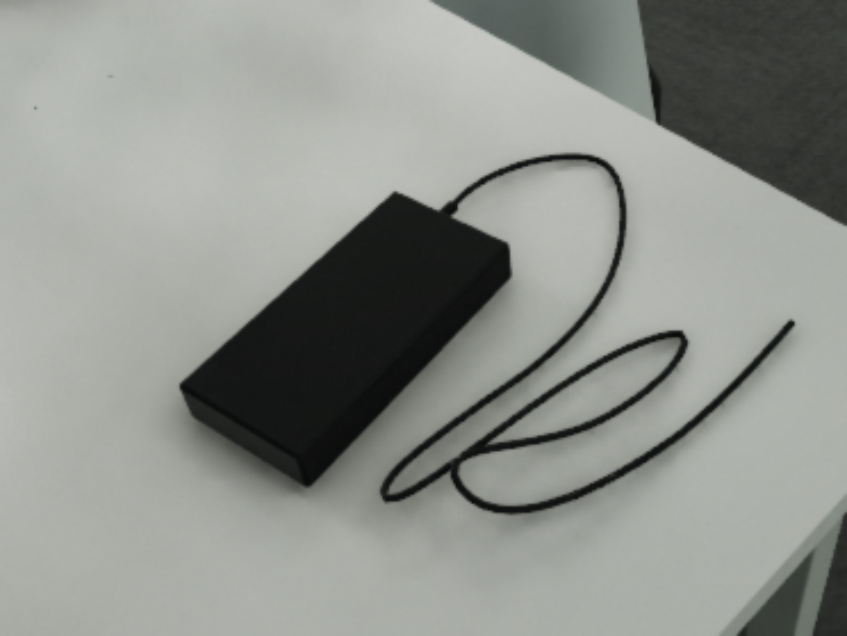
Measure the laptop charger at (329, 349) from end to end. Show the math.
Physical span ≈ 18.7 cm
Edge pixels: (235, 444), (458, 221)
Span in the image = √((458 - 235)² + (444 - 221)²) = 315 px
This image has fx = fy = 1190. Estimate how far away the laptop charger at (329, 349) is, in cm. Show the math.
Depth = focal length × physical span / span in the image = 1190 × 18.7 / 315 = 70.6 cm
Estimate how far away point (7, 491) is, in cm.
63.5
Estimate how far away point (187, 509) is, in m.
0.62
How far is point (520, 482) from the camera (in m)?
0.62
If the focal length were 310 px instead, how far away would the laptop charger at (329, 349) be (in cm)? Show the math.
Depth = focal length × physical span / span in the image = 310 × 18.7 / 315 = 18.4 cm
